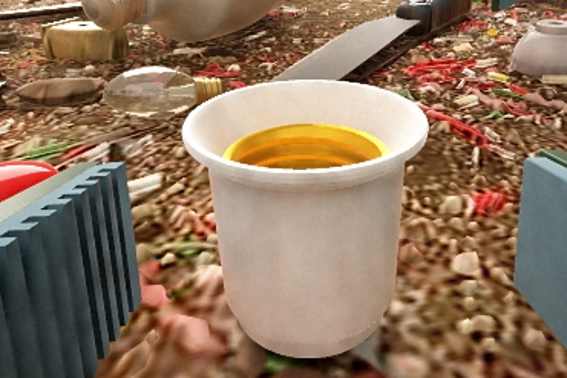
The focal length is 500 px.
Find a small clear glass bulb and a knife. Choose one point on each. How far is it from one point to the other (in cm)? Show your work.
Small clear glass bulb: at (140, 89), depth ≈ 18.6 cm
Knife: at (344, 51), depth ≈ 25.7 cm
Difference in the image plane ≈ 8.5 cm
Depth difference = 25.7 - 18.6 = 7.1 cm
Straight-line distance = sqrt(difference in the image plane^2 + depth difference^2) = sqrt(8.5^2 + 7.1^2) = 11.1 cm
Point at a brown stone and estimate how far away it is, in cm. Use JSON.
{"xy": [52, 87], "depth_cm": 21.1}
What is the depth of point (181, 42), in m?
0.313
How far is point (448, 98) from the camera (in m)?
0.216
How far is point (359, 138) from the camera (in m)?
0.094
